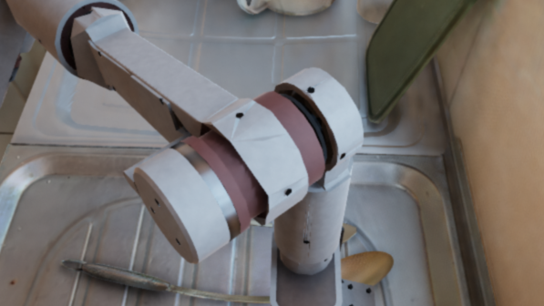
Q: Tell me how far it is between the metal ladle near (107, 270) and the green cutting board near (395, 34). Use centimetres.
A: Approximately 44.7 centimeters.
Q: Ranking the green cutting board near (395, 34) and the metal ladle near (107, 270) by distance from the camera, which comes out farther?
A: It's the green cutting board.
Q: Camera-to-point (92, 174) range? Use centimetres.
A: I'd estimate 67.2 centimeters.
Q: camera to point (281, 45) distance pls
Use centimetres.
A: 82.6 centimeters.
